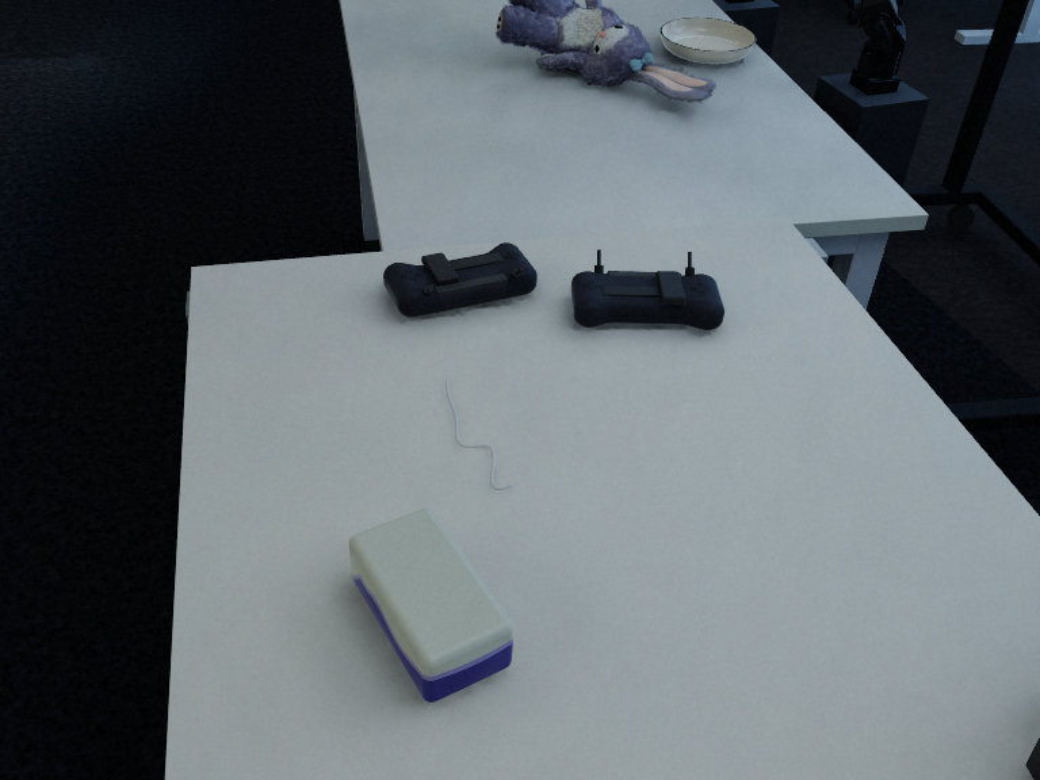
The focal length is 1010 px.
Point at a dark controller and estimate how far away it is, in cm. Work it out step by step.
Pixel: (442, 279)
Edges: (388, 292), (530, 264)
Apparent span = √((530 - 388)² + (292 - 264)²) = 145 px
Actual span ≈ 17.4 cm
Depth = focal length × actual span / apparent span = 1010 × 17.4 / 145 = 121.2 cm
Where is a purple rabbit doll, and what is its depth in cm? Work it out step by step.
Pixel: (550, 33)
Edges: (501, 11), (716, 83)
Apparent span = √((716 - 501)² + (83 - 11)²) = 227 px
Actual span ≈ 38.5 cm
Depth = focal length × actual span / apparent span = 1010 × 38.5 / 227 = 171.3 cm
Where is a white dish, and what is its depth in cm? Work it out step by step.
Pixel: (729, 48)
Edges: (662, 40), (755, 40)
Apparent span = 755 - 662 = 93 px
Actual span ≈ 18.0 cm
Depth = focal length × actual span / apparent span = 1010 × 18.0 / 93 = 195.5 cm
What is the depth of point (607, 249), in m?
1.32
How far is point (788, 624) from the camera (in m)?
0.85
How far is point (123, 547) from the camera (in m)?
1.88
